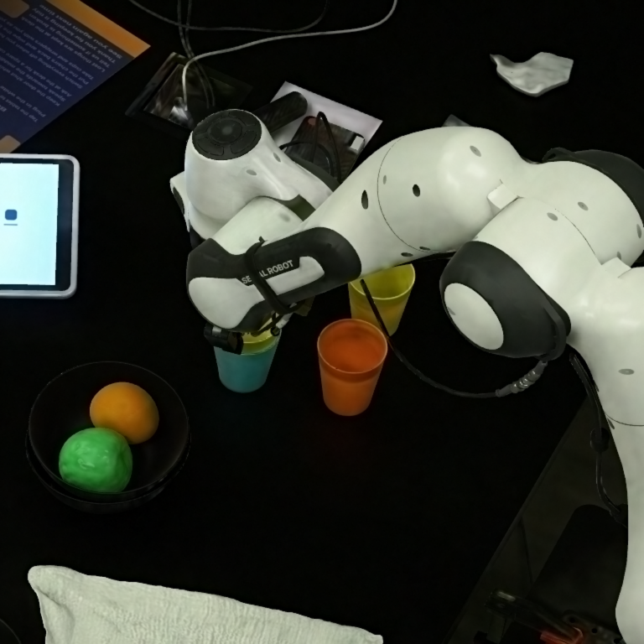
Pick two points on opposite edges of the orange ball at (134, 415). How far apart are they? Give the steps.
Real span ≈ 7.5 cm
Edges: (95, 395), (157, 427)
Span in the image = sqrt((157 - 95)^2 + (427 - 395)^2) = 70 px
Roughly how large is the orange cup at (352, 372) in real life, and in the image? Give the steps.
Real span ≈ 11.0 cm
Edges: (352, 318), (352, 415)
Span in the image = 415 - 318 = 97 px
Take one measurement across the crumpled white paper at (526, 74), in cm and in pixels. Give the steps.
Real span ≈ 9.1 cm
Edges: (498, 76), (570, 73)
Span in the image = sqrt((570 - 498)^2 + (76 - 73)^2) = 72 px
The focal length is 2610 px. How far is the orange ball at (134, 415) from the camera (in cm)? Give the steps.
Distance from the camera = focal length * real span / span in the image = 2610 * 7.5 / 70 = 279.6 cm
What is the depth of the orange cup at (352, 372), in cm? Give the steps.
Distance from the camera = focal length * real span / span in the image = 2610 * 11.0 / 97 = 296.0 cm
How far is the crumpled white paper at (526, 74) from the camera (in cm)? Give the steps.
Distance from the camera = focal length * real span / span in the image = 2610 * 9.1 / 72 = 329.9 cm
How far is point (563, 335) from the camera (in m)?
2.19
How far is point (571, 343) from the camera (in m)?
2.22
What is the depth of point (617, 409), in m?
2.22
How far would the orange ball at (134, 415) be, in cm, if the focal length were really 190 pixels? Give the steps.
Distance from the camera = focal length * real span / span in the image = 190 * 7.5 / 70 = 20.4 cm
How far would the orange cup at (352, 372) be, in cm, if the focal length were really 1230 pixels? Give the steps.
Distance from the camera = focal length * real span / span in the image = 1230 * 11.0 / 97 = 139.5 cm
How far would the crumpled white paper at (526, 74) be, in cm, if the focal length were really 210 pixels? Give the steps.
Distance from the camera = focal length * real span / span in the image = 210 * 9.1 / 72 = 26.5 cm
